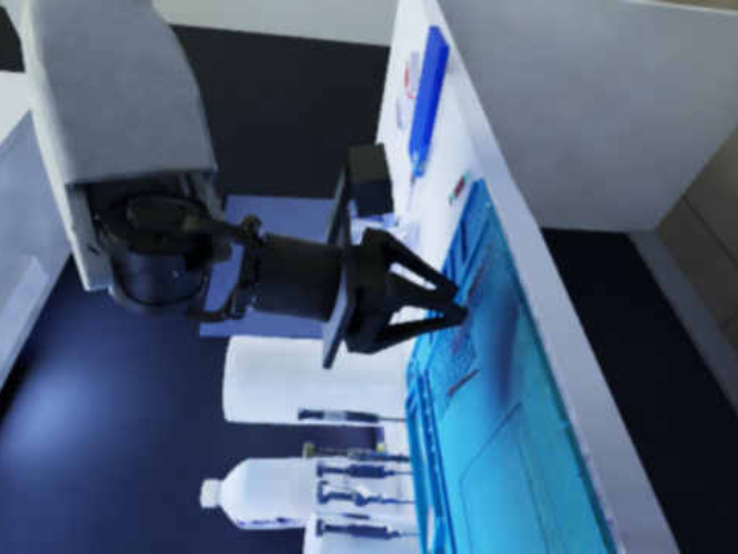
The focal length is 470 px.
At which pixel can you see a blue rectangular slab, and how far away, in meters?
(425, 125), 0.520 meters

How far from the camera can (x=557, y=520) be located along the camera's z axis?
23.9 centimetres

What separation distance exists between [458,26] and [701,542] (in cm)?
90.9

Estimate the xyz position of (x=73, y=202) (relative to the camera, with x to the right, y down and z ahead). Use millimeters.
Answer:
(-172, -43, 267)

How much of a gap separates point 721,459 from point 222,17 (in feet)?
6.27

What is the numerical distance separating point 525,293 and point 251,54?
63.48 inches

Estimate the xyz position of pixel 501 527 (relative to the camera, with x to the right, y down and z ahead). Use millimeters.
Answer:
(86, 162, 303)

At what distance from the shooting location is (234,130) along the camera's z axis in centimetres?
129.1

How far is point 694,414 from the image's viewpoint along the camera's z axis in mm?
869

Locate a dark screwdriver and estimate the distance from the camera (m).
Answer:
(323, 527), 0.458 m

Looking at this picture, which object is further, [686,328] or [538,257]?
[686,328]

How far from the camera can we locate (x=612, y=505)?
205 millimetres

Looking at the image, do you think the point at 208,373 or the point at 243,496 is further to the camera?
the point at 208,373

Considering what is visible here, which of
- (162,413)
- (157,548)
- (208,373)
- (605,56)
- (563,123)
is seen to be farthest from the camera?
(563,123)

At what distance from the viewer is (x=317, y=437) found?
74.6cm

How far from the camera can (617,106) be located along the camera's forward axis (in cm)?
93.9

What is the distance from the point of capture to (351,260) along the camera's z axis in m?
0.31

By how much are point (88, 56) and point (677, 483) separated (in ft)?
3.16

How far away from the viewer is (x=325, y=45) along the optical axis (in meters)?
1.73
